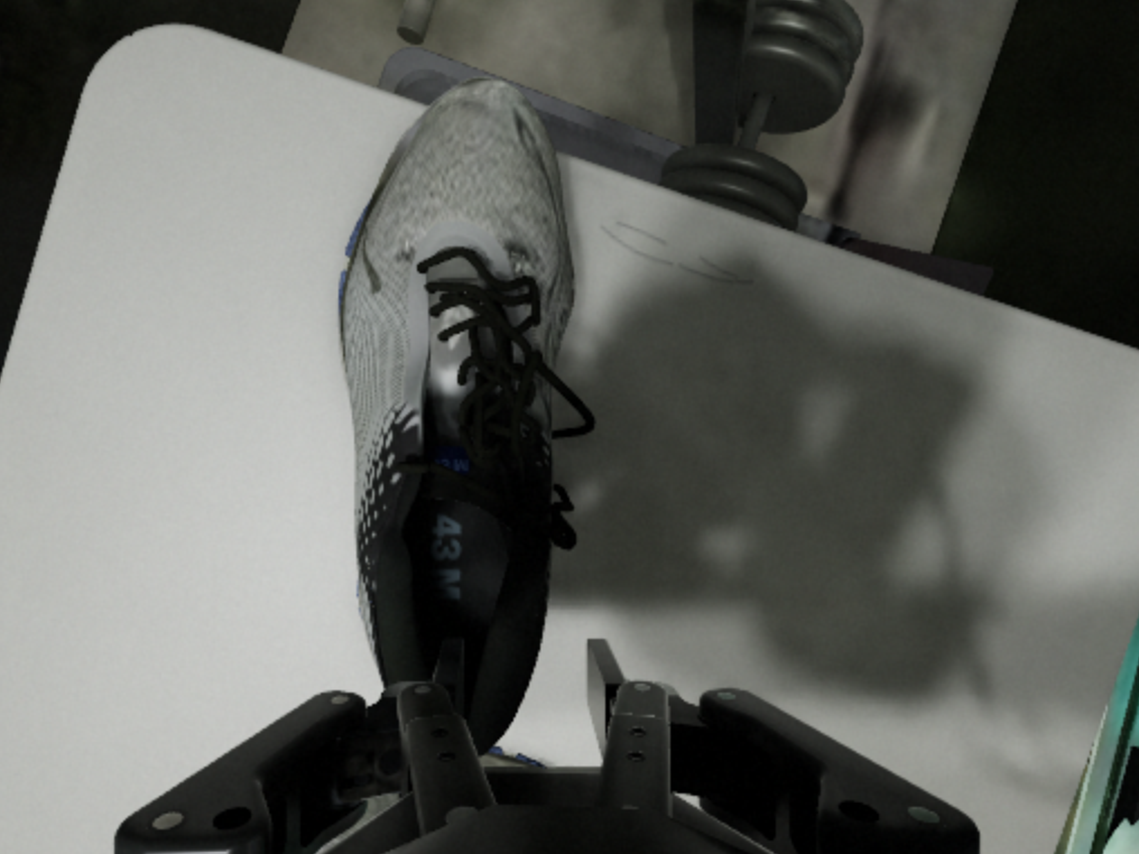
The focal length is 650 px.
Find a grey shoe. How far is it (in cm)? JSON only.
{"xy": [456, 234], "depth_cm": 26.3}
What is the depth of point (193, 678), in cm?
33.1
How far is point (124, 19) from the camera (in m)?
1.128
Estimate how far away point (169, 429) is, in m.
0.324
